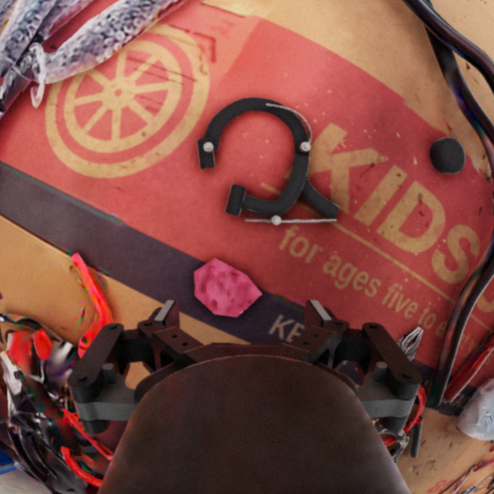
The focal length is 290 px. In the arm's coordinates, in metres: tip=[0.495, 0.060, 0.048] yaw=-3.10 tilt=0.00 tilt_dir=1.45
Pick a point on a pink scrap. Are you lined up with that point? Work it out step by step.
Pink scrap: pixel (233, 288)
Going straight down, the gripper lands at: (241, 288)
Error right in the image ≈ -0.006 m
Error up in the image ≈ -0.001 m
Image right, in the arm's axes = (cos(yaw), sin(yaw)) = (cos(-3.10), sin(-3.10)) = (-0.999, -0.042)
Image up, in the arm's axes = (-sin(yaw), cos(yaw)) = (0.042, -0.999)
Move = error right · image right + error up · image up = -0.006 · (-0.999, -0.042) + (-0.001) · (0.042, -0.999) = (0.006, 0.001) m
New position = tip + move = (0.495, 0.060) + (0.006, 0.001) = (0.501, 0.061) m
Distance to move = √(0.006² + 0.001²) = 0.006 m
Lined up (within 0.02 m)? 0.006 < 0.02, so yes
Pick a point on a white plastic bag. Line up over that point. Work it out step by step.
White plastic bag: pixel (492, 403)
Going straight down, the gripper lands at: (241, 288)
Error right in the image ≈ 0.357 m
Error up in the image ≈ -0.170 m
Image right, in the arm's axes = (cos(yaw), sin(yaw)) = (cos(-3.10), sin(-3.10)) = (-0.999, -0.042)
Image up, in the arm's axes = (-sin(yaw), cos(yaw)) = (0.042, -0.999)
Move = error right · image right + error up · image up = 0.357 · (-0.999, -0.042) + (-0.170) · (0.042, -0.999) = (-0.364, 0.155) m
New position = tip + move = (0.495, 0.060) + (-0.364, 0.155) = (0.131, 0.215) m
Distance to move = √((-0.364)² + 0.155²) = 0.396 m
Lined up already (within 0.02 m)? 0.396 ≥ 0.02, so no
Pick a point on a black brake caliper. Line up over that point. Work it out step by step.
Black brake caliper: pixel (262, 104)
Going straight down, the gripper lands at: (241, 288)
Error right in the image ≈ 0.018 m
Error up in the image ≈ 0.158 m
Image right, in the arm's axes = (cos(yaw), sin(yaw)) = (cos(-3.10), sin(-3.10)) = (-0.999, -0.042)
Image up, in the arm's axes = (-sin(yaw), cos(yaw)) = (0.042, -0.999)
Move = error right · image right + error up · image up = 0.018 · (-0.999, -0.042) + 0.158 · (0.042, -0.999) = (-0.011, -0.159) m
New position = tip + move = (0.495, 0.060) + (-0.011, -0.159) = (0.484, -0.099) m
Distance to move = √((-0.011)² + (-0.159)²) = 0.159 m
Lined up already (within 0.02 m)? 0.159 ≥ 0.02, so no
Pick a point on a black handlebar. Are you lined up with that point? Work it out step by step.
Black handlebar: pixel (482, 126)
Going straight down, the gripper lands at: (241, 288)
Error right in the image ≈ 0.226 m
Error up in the image ≈ 0.163 m
Image right, in the arm's axes = (cos(yaw), sin(yaw)) = (cos(-3.10), sin(-3.10)) = (-0.999, -0.042)
Image up, in the arm's axes = (-sin(yaw), cos(yaw)) = (0.042, -0.999)
Move = error right · image right + error up · image up = 0.226 · (-0.999, -0.042) + 0.163 · (0.042, -0.999) = (-0.219, -0.172) m
New position = tip + move = (0.495, 0.060) + (-0.219, -0.172) = (0.276, -0.112) m
Distance to move = √((-0.219)² + (-0.172)²) = 0.278 m
Lined up (within 0.02 m)? 0.278 ≥ 0.02, so no
